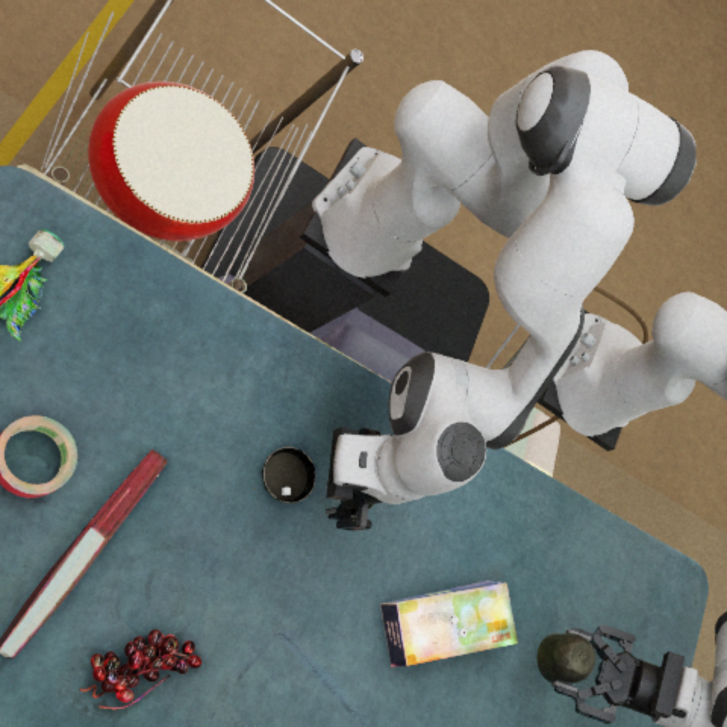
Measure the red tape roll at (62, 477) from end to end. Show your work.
Physical size ≈ 10.4 cm
Opposite edges: (3, 487), (64, 427)
Size in the image = √((64 − 3)² + (487 − 427)²) = 86 px
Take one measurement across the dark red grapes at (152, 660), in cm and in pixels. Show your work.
Physical size ≈ 15.4 cm
Opposite edges: (82, 691), (193, 643)
Size in the image = √((193 − 82)² + (691 − 643)²) = 121 px
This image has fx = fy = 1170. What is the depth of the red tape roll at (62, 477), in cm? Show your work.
Depth = focal length × physical size ÷ size in the image = 1170 × 10.4 ÷ 86 = 141.5 cm
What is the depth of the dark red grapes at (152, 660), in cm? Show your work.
Depth = focal length × physical size ÷ size in the image = 1170 × 15.4 ÷ 121 = 148.9 cm
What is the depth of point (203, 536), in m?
1.636
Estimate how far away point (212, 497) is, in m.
1.656
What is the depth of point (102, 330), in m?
1.619
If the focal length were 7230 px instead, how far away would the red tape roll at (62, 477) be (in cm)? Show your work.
Depth = focal length × physical size ÷ size in the image = 7230 × 10.4 ÷ 86 = 874.3 cm
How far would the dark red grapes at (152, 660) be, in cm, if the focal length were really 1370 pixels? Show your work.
Depth = focal length × physical size ÷ size in the image = 1370 × 15.4 ÷ 121 = 174.4 cm
